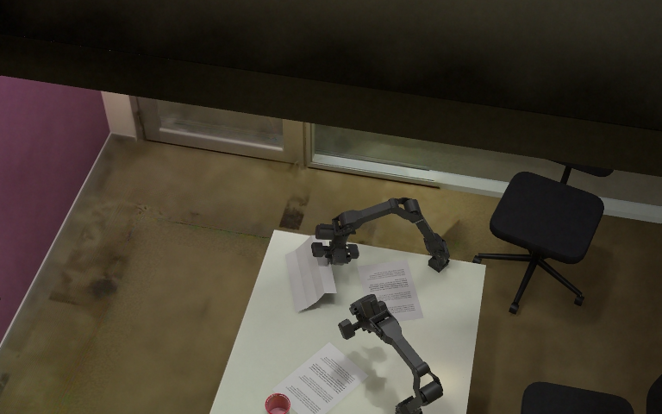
Input: Can you measure point (601, 410) to the white printed sheet at pixel (325, 372)? Measure in metres. Roughly is fine. Number only.
Output: 1.1
Input: What depth would a depth sensor at the camera report for the white printed sheet at pixel (325, 372)? Measure in metres. Roughly is fine. Number only.
Output: 3.5
Input: how far away is point (601, 410) from the camera in this shot
Measure in metres. Roughly is fine. Number only.
Output: 3.7
Input: Please compare point (541, 178) and point (432, 290) and say which is nearer to the camera.
Output: point (432, 290)
Input: Quick one: depth of point (306, 354)? Measure in metres. Roughly is fine. Number only.
Output: 3.5
Input: Compute the depth of point (286, 388) in camera coordinates. Measure in metres. Roughly is fine. Number only.
Output: 3.4
Input: In this picture, how far from the camera is point (402, 374)? Measure in metres. Roughly is fine. Number only.
Output: 3.5
Input: Under 2m from the camera, point (325, 248)?
Output: no
